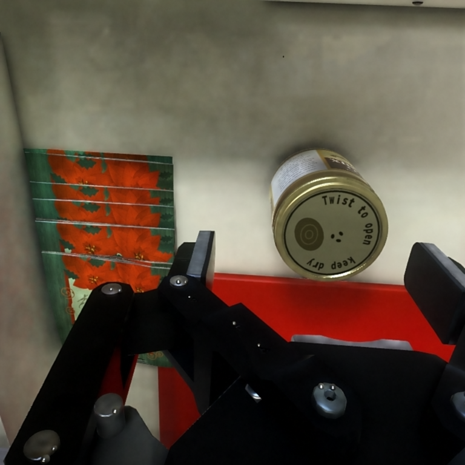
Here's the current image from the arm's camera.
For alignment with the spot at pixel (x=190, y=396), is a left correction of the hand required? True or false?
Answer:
True.
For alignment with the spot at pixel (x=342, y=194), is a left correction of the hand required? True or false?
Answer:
False.
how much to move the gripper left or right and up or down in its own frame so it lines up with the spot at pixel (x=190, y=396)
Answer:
Go 8.6cm left and 26.8cm down.
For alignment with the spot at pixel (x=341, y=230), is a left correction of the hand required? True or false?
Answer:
False.
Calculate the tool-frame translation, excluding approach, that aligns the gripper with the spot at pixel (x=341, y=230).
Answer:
It's 3.3cm right and 2.4cm down.
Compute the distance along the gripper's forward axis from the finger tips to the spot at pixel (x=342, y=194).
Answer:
Around 6.9cm to go.
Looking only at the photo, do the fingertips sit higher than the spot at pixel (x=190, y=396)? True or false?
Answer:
True.
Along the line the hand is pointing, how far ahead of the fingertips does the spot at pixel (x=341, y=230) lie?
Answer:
The spot at pixel (x=341, y=230): 6.9cm.
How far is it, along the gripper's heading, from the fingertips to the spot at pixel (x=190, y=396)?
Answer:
Roughly 15.0cm.
